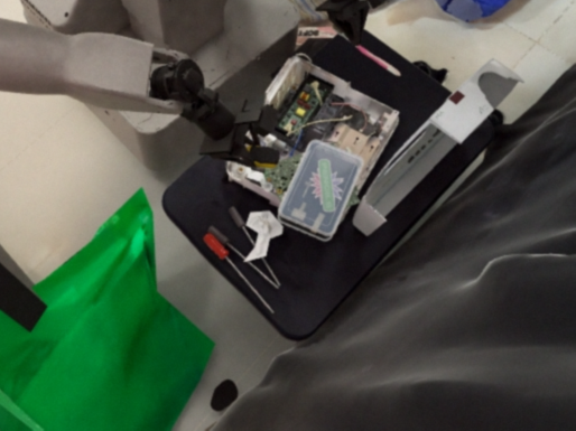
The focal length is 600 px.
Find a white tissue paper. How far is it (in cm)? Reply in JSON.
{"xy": [253, 222], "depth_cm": 119.8}
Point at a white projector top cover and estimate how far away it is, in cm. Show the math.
Location: (457, 118)
Edge pixels: (353, 223), (508, 68)
Span in the image = sqrt((508 - 353)^2 + (223 - 68)^2) = 219 px
Real span ≈ 37.5 cm
Depth = focal length * real span / span in the image = 600 * 37.5 / 219 = 102.7 cm
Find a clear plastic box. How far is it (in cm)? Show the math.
Location: (309, 202)
Edge pixels: (301, 232), (337, 147)
Span in the image = sqrt((337 - 301)^2 + (232 - 147)^2) = 92 px
Real span ≈ 17.3 cm
Depth = focal length * real span / span in the image = 600 * 17.3 / 92 = 112.8 cm
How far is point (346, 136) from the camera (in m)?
1.205
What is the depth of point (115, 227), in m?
1.263
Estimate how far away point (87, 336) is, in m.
1.241
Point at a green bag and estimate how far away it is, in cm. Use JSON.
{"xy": [63, 374], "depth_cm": 122.2}
